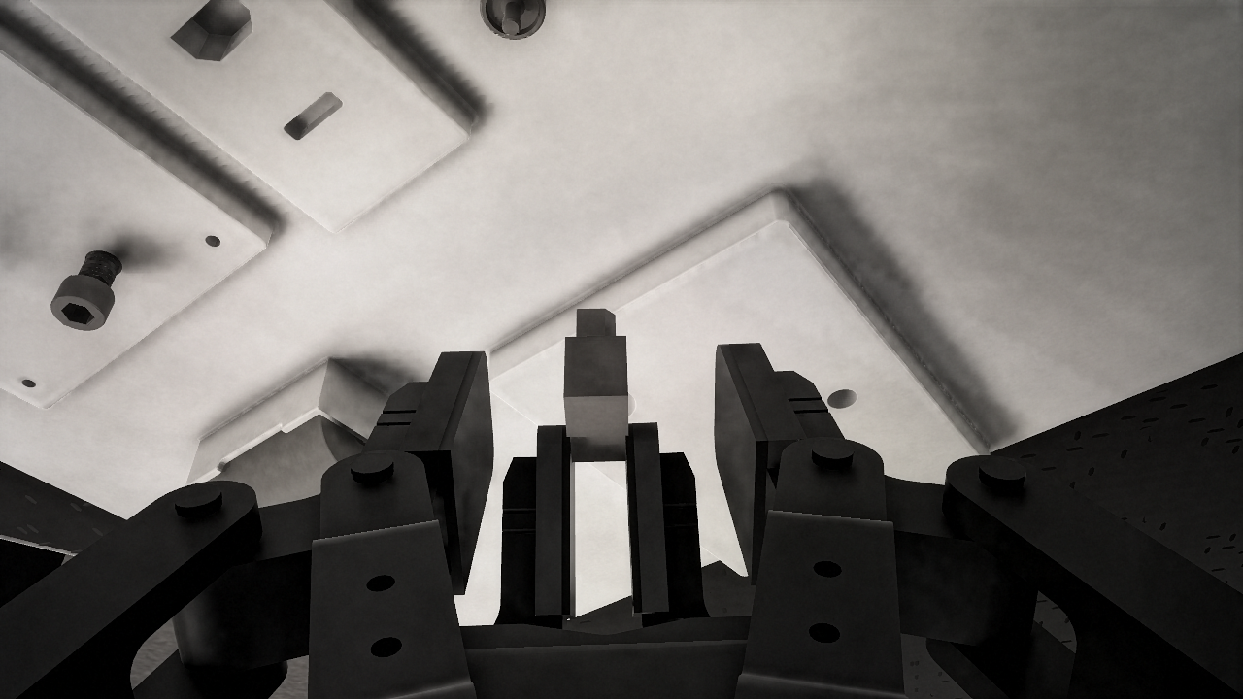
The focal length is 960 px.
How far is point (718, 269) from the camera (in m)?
0.26
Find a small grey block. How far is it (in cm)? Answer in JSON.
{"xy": [584, 352], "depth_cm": 19.0}
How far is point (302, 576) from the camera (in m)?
0.11
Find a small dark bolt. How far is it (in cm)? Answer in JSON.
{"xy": [82, 299], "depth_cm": 24.0}
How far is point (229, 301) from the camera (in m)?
0.28
